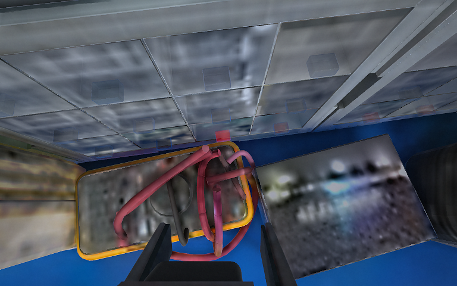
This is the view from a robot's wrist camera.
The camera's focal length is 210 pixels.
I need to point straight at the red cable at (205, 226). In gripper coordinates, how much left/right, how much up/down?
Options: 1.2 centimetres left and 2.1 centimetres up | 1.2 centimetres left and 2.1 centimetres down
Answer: 1.2 centimetres left and 2.1 centimetres down
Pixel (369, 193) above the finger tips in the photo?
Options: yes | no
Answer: yes
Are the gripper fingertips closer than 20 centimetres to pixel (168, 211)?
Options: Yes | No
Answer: Yes
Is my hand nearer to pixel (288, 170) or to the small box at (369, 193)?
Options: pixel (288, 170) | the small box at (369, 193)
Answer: pixel (288, 170)
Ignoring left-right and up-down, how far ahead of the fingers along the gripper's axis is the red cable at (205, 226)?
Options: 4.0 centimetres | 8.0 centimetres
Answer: 4.0 centimetres
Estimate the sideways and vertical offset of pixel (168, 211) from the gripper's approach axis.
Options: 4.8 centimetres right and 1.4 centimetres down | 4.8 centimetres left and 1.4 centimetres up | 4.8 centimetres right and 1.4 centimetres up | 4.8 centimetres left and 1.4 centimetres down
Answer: 4.8 centimetres left and 1.4 centimetres down
